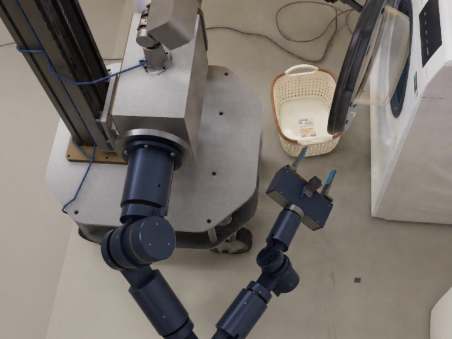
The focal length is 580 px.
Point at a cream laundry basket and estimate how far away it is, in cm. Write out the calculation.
Position in the image: (308, 110)
Endpoints: (302, 64), (310, 155)
Size in the image = √((310 - 302)² + (155 - 64)²) = 91 px
Physical size ≈ 31.6 cm
Distance from the camera = focal length · physical size / size in the image = 580 · 31.6 / 91 = 201.4 cm
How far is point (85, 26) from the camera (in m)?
1.323
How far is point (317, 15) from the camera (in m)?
2.309
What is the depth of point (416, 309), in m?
1.751
